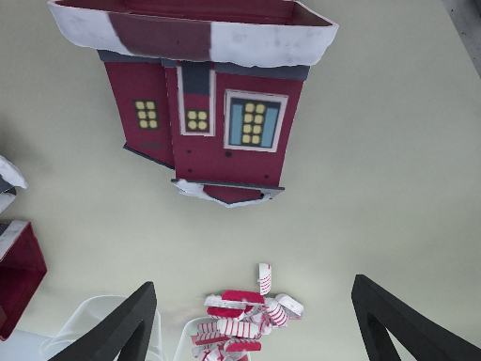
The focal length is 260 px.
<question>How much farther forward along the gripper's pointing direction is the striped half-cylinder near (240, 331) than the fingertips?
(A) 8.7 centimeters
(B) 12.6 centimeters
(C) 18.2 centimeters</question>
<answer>(B)</answer>
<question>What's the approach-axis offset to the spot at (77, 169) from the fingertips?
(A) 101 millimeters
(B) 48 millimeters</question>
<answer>(A)</answer>
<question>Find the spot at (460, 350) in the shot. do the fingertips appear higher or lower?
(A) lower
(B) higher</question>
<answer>(B)</answer>
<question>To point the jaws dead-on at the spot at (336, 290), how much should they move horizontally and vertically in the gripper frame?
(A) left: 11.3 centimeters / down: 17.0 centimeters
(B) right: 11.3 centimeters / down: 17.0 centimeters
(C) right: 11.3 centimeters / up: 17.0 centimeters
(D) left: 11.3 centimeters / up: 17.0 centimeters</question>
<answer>(B)</answer>
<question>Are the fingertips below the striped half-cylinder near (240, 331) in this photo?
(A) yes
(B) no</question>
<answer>(B)</answer>
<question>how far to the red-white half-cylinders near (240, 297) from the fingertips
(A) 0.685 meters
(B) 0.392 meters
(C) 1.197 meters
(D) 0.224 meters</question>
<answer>(D)</answer>
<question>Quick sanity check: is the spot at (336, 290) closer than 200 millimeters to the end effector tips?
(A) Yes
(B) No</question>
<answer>(B)</answer>
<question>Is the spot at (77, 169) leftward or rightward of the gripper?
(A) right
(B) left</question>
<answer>(B)</answer>
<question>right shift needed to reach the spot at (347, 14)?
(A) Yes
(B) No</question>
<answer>(A)</answer>
